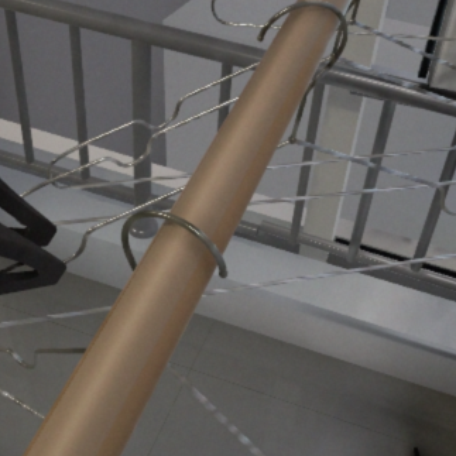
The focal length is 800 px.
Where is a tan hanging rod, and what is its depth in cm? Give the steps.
Pixel: (79, 436)
Edge pixels: (70, 376), (140, 417)
Apparent span = sqrt((140 - 70)^2 + (417 - 376)^2) = 81 px
True span ≈ 2.4 cm
Distance = focal length * true span / apparent span = 800 * 2.4 / 81 = 23.7 cm
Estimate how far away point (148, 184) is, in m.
1.605
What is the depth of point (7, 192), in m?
0.426
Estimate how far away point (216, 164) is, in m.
0.299
